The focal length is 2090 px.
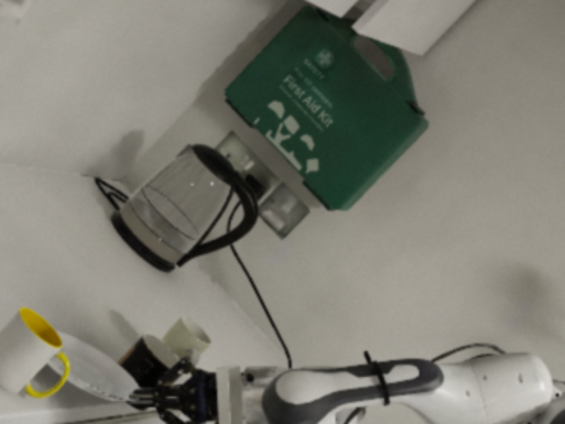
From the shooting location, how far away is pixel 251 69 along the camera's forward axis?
423.5 centimetres

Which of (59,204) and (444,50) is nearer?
(59,204)

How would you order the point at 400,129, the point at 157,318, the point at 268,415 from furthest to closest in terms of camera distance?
the point at 400,129 > the point at 157,318 > the point at 268,415

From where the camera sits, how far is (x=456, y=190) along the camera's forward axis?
418.3cm

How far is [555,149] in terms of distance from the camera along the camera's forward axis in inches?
162.50

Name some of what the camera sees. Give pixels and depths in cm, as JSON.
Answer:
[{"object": "clear glass kettle", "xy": [154, 212], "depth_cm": 404.0}]

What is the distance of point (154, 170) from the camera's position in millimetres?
4376

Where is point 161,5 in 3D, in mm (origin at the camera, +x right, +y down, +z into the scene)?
(-221, -378, 3817)

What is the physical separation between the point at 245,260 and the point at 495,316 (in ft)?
1.760

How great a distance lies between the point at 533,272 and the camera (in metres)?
4.130

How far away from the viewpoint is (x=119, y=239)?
4.039 metres

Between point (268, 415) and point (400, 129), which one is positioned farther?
point (400, 129)

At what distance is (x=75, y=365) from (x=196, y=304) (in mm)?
942

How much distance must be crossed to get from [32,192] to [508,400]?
1192 mm

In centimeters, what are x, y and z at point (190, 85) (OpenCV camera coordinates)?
(-18.8, -25.8, 426.8)

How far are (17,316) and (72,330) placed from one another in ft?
1.465

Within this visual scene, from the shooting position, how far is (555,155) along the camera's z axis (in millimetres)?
4127

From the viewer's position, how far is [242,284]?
430.8cm
